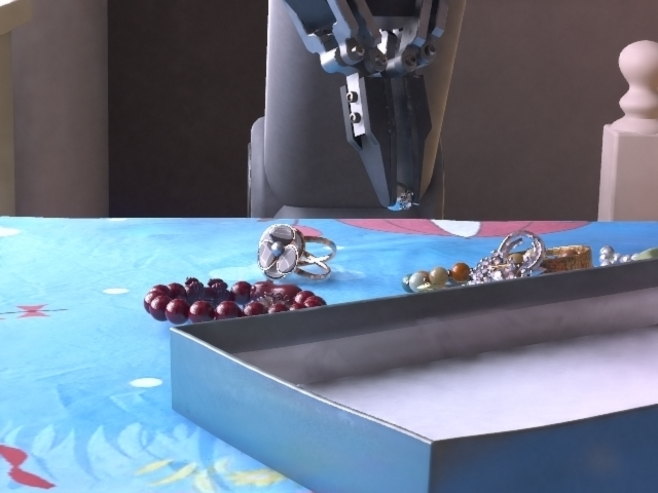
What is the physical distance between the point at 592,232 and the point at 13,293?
39.5cm

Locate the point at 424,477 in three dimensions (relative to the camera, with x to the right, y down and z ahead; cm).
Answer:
(2.9, 7.1, 48.7)

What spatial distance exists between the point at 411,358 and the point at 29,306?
219 millimetres

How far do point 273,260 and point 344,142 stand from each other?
62.2cm

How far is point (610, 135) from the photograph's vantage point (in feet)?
6.061

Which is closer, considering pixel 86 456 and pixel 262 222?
pixel 86 456

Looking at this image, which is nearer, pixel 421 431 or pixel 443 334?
pixel 421 431

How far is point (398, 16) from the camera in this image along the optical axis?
750mm

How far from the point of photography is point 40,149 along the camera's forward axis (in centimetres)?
225.2

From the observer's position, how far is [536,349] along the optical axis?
72.3 centimetres

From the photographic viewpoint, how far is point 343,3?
72.3cm

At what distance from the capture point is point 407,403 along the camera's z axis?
637mm

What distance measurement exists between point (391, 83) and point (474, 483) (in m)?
0.300

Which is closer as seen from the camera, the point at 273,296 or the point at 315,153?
the point at 273,296

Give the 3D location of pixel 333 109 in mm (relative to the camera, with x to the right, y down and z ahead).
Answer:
(4, -125, 1434)

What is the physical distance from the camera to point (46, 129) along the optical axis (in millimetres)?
2304

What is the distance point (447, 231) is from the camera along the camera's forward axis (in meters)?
1.023
